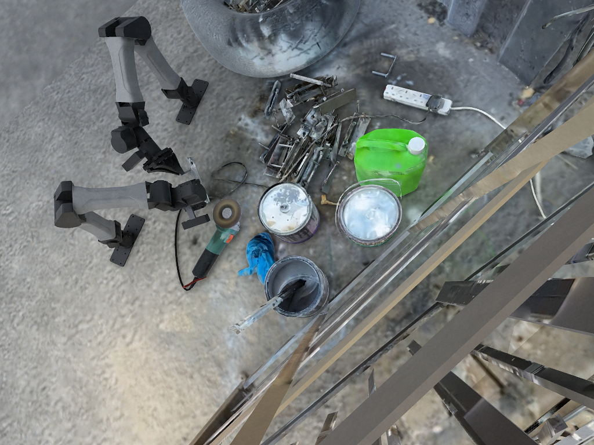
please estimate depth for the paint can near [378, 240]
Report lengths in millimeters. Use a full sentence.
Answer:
The range from the camera to the paint can near [378, 240] is 925 millimeters.
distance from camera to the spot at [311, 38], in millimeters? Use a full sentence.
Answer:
The camera is separated from the spot at [311, 38] by 1149 millimeters.
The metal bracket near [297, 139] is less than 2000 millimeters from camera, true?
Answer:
yes
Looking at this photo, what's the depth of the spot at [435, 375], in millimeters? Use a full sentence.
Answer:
The spot at [435, 375] lies at roughly 150 millimeters from the camera.
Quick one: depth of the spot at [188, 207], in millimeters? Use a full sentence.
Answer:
The spot at [188, 207] appears at a camera distance of 1117 millimeters.
